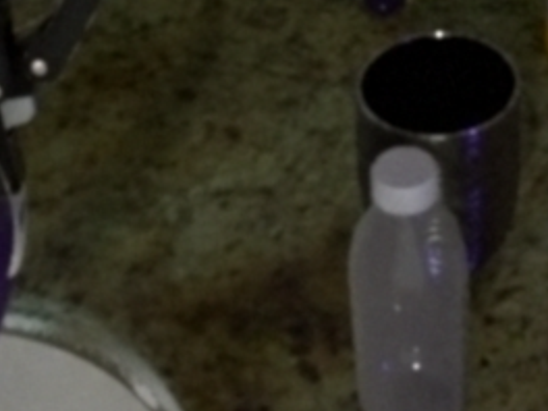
From the lens, the clear bottle at column 426, row 362 is about 69 cm away.
The segment joining the spot at pixel column 189, row 245 and the clear bottle at column 426, row 362 has a length of 20 cm.
The spot at pixel column 177, row 382 lies at roughly 77 cm from the camera.
The front-to-back separation from the spot at pixel column 127, row 355 back to the spot at pixel column 310, row 42 is 17 cm.
The distance separating the spot at pixel column 94, row 216 and the spot at pixel column 532, row 376 is roughly 27 cm.
The range from the camera to the spot at pixel column 189, row 245 is 84 cm.
The camera sees the spot at pixel column 94, row 216 at a depth of 86 cm.
The distance between the lens and the spot at pixel column 532, row 376 is 75 cm.
